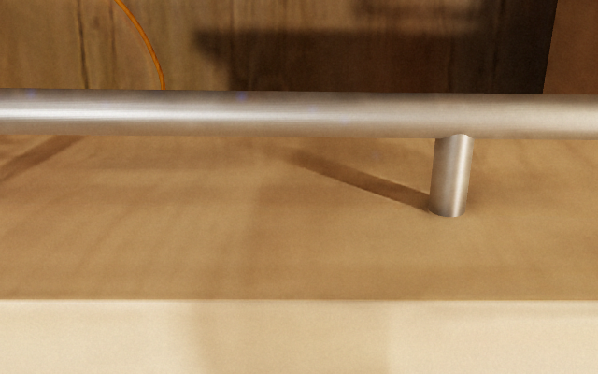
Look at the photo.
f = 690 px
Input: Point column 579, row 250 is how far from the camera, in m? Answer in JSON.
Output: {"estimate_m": 0.160}
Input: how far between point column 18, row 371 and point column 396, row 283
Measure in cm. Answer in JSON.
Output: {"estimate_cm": 8.1}
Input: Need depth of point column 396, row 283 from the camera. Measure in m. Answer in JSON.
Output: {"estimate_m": 0.146}
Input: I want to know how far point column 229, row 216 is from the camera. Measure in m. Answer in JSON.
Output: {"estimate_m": 0.174}
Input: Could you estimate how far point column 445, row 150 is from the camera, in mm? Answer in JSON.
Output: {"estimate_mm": 169}
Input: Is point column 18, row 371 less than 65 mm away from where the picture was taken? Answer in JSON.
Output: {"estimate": false}
